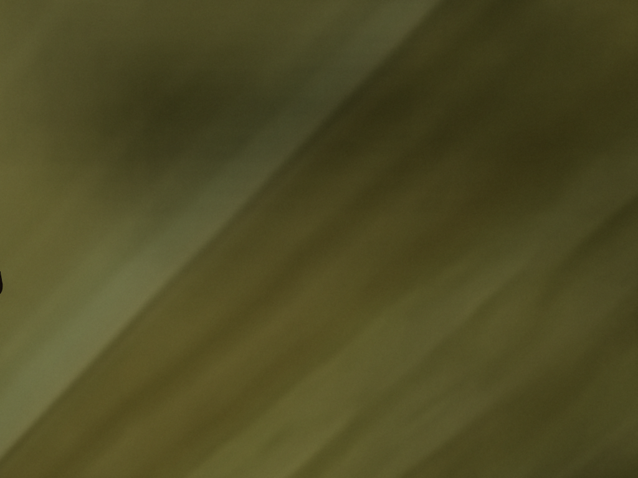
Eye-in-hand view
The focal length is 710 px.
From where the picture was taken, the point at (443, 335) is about 17.8 cm away.
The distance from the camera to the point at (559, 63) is 15.7 cm.
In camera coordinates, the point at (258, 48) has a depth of 15.4 cm.
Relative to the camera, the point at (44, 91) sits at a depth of 15.6 cm.
